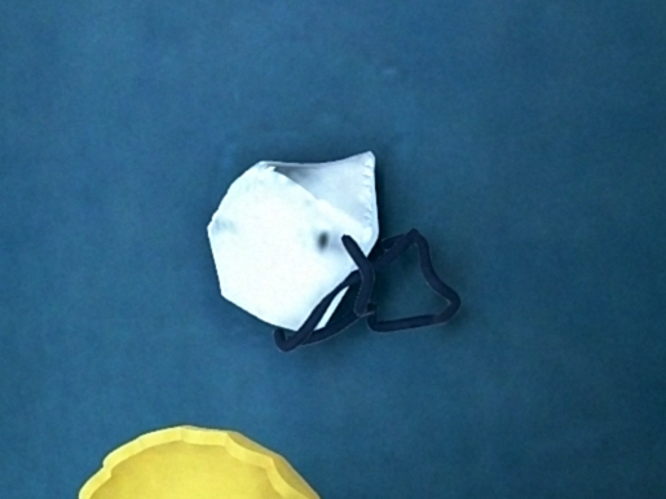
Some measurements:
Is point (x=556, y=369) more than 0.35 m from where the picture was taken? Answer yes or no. no
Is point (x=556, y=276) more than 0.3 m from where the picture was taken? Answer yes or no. no
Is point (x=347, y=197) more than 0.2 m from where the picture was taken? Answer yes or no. yes
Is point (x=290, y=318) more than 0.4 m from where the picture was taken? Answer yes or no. no
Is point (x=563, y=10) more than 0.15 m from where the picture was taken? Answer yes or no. yes
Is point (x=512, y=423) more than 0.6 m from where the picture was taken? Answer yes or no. no
